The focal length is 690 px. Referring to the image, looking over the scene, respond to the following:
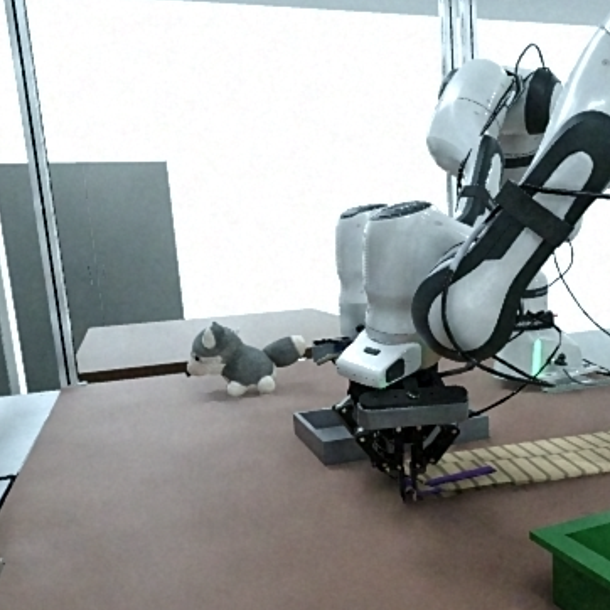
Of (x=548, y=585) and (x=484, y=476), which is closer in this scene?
(x=548, y=585)

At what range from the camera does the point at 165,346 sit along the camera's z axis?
262.0 cm

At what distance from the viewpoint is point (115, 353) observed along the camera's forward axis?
253.8 centimetres

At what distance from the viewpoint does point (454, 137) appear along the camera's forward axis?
103.2cm

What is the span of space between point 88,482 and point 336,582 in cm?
53.7

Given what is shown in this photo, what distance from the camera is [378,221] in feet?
2.377

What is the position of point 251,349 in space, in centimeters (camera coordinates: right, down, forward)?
(-11.9, 10.7, 162.3)

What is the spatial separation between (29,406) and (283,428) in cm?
75.4

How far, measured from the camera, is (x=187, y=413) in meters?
1.482

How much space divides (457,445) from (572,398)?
37.6 cm

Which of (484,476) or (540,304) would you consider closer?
(484,476)

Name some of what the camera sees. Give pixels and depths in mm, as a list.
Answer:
- shirt [519,470]: 902 mm

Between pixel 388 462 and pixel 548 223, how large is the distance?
0.383 metres

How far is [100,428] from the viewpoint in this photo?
1415 millimetres

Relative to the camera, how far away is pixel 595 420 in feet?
3.774

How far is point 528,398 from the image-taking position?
1.351 meters

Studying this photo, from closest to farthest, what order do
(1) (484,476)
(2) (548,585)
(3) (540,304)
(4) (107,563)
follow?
(2) (548,585), (4) (107,563), (1) (484,476), (3) (540,304)

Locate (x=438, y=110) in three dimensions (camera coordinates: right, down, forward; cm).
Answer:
(20.9, -29.8, 107.9)
